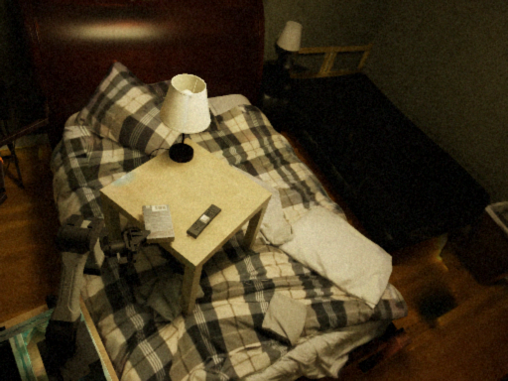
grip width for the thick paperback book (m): 0.11
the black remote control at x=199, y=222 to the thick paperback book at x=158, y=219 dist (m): 0.17
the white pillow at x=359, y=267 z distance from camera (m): 1.97
